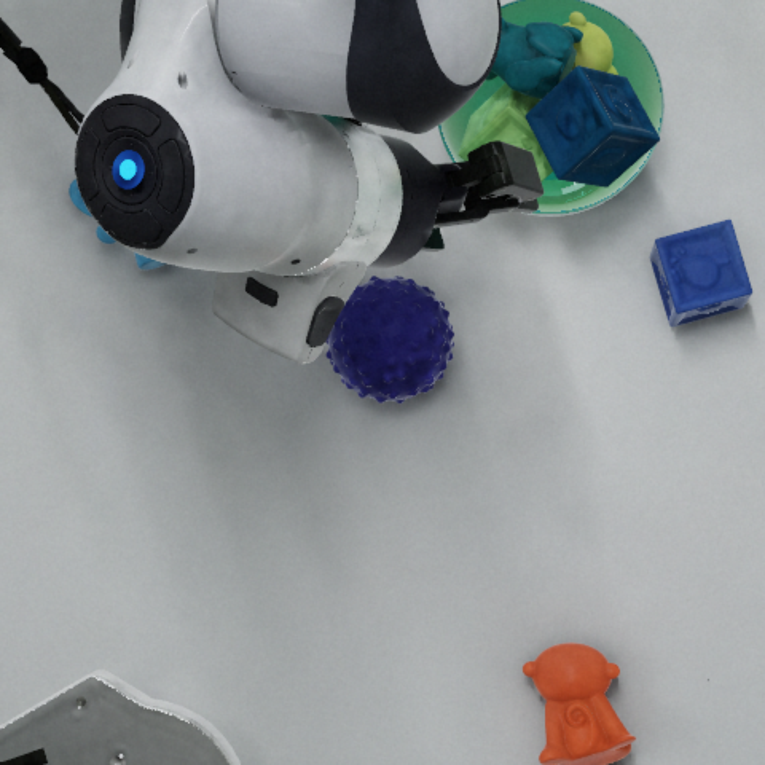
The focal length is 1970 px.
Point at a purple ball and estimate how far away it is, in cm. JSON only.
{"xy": [392, 359], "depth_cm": 128.0}
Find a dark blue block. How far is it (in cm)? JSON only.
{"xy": [593, 115], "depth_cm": 126.6}
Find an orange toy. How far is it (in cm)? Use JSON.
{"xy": [584, 670], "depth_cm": 130.0}
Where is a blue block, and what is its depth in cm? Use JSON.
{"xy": [706, 268], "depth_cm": 132.4}
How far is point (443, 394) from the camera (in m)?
1.358
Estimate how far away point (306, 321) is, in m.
1.031
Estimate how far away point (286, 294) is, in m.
1.032
